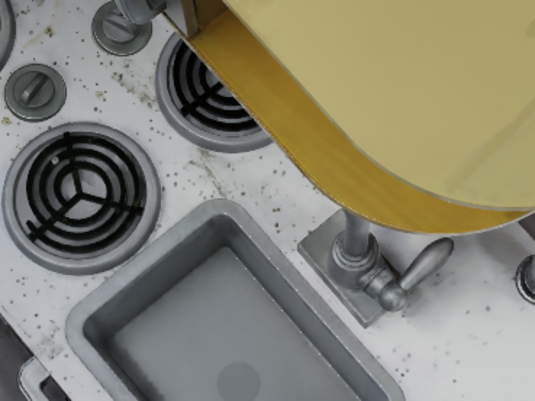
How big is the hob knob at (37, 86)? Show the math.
Actual span: about 3.4 cm
Opposite edges: (20, 104), (47, 76)
Span in pixels = sqrt((47 - 20)^2 + (104 - 76)^2) = 39 px
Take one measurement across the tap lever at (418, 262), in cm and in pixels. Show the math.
Actual span: about 7.6 cm
Opposite edges: (378, 303), (444, 237)
Span in pixels = sqrt((444 - 378)^2 + (303 - 237)^2) = 93 px
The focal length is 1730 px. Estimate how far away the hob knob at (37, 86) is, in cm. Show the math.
Depth = focal length * actual span / span in pixels = 1730 * 3.4 / 39 = 150.8 cm
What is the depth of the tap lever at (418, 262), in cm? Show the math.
Depth = focal length * actual span / span in pixels = 1730 * 7.6 / 93 = 141.4 cm
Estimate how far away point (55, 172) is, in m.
1.484
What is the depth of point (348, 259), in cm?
139.2
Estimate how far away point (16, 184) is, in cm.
147.9
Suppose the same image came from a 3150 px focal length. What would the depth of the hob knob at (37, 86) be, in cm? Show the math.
Depth = focal length * actual span / span in pixels = 3150 * 3.4 / 39 = 274.6 cm
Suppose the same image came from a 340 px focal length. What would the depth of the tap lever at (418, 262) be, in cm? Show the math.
Depth = focal length * actual span / span in pixels = 340 * 7.6 / 93 = 27.8 cm
